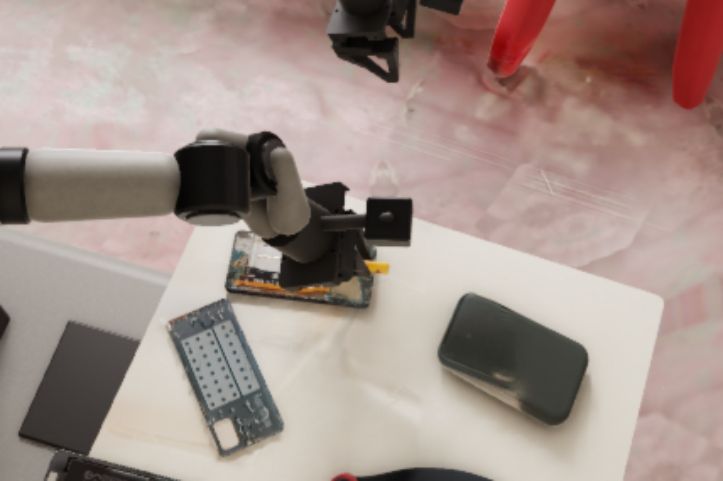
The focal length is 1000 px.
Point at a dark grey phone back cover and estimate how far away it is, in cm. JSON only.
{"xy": [233, 397], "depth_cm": 101.6}
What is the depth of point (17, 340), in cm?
160.0
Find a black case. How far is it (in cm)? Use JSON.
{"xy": [483, 336], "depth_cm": 102.1}
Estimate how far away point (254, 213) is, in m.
0.903
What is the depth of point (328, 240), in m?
0.934
